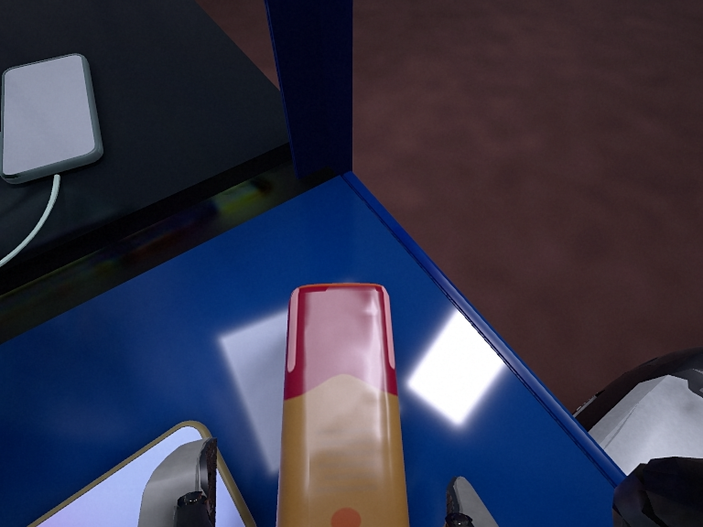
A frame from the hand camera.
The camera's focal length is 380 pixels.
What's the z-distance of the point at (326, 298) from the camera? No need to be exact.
19 cm

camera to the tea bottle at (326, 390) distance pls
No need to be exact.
16 cm

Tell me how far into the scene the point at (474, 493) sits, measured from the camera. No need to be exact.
15 cm

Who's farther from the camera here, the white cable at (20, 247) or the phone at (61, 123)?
The phone

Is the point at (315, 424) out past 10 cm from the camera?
Yes

